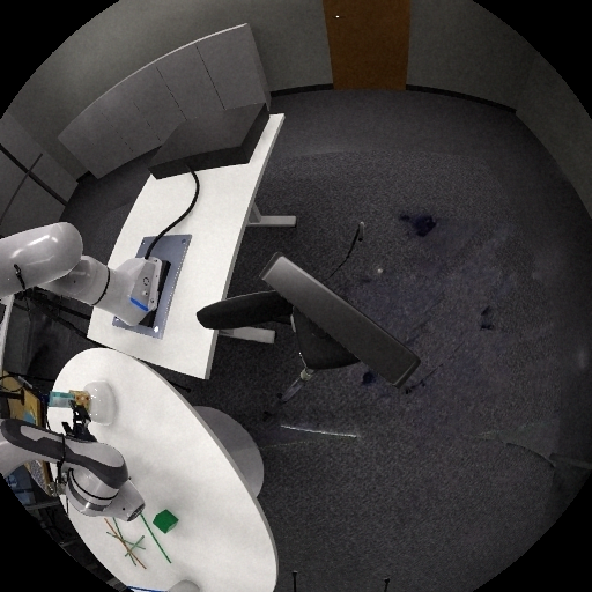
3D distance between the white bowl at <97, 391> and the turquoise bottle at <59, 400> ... 141 mm
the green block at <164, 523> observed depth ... 353 mm
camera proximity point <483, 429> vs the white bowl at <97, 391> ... The white bowl at <97, 391>
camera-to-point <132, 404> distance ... 533 mm
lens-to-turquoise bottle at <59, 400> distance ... 369 mm
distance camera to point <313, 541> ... 835 mm
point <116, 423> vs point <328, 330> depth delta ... 318 mm
